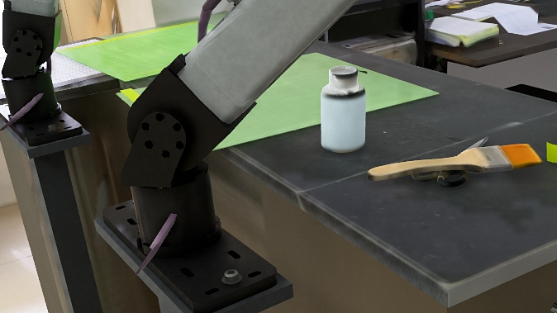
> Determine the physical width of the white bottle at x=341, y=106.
2 inches.
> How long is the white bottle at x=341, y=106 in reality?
4 inches.
